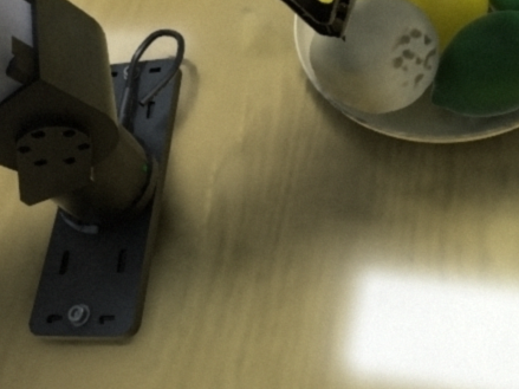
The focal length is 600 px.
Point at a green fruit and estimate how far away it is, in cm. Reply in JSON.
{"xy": [503, 76], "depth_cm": 32.4}
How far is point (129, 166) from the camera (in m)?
0.369
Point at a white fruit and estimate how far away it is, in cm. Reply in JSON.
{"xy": [378, 66], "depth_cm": 32.4}
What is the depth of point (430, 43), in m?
0.338
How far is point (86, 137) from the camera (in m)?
0.294
